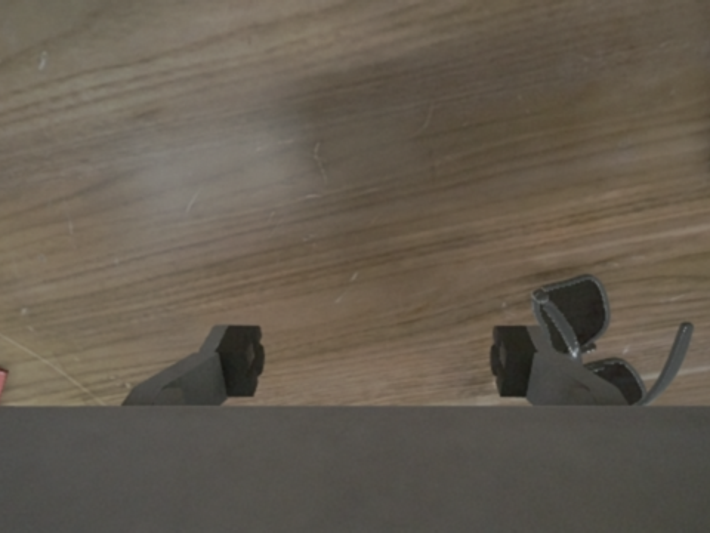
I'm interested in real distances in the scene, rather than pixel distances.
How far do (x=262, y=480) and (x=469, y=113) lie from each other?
199 millimetres

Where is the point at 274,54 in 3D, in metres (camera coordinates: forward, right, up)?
(0.222, -0.038, 0.100)

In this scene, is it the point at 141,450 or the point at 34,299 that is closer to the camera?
the point at 141,450

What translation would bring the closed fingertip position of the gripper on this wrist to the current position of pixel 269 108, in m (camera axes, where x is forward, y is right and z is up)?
(0.073, -0.050, 0.103)

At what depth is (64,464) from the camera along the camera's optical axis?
96mm

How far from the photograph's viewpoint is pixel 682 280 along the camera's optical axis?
0.893 ft

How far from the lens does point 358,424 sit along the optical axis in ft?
0.333

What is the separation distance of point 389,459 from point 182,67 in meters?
0.207

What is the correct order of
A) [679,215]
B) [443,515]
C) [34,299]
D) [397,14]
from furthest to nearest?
1. [34,299]
2. [679,215]
3. [397,14]
4. [443,515]

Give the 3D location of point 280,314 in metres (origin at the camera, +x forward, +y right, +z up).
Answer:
(0.286, -0.045, -0.029)

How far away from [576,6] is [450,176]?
3.78 inches

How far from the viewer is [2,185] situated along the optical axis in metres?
0.253

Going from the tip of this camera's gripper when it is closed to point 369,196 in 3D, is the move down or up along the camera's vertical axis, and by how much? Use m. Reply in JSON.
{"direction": "up", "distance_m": 0.063}

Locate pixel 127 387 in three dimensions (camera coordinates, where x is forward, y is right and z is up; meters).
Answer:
(0.312, -0.147, -0.078)

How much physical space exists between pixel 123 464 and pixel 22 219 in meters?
0.221

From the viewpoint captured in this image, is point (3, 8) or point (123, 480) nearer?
point (123, 480)

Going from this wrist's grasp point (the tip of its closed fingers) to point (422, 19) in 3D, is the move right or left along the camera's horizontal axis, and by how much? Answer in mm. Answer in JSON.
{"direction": "right", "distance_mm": 24}

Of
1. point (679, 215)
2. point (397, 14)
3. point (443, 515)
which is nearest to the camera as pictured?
point (443, 515)

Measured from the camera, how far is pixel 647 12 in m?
0.210

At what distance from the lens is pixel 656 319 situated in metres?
0.285

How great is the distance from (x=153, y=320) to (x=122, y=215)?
0.221ft

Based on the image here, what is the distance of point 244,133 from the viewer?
239 millimetres

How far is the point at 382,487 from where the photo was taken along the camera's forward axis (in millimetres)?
88

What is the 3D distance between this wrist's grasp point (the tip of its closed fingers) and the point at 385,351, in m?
0.142

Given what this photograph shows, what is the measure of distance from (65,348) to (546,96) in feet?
1.031

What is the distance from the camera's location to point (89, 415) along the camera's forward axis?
0.355ft

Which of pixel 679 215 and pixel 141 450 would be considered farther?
pixel 679 215
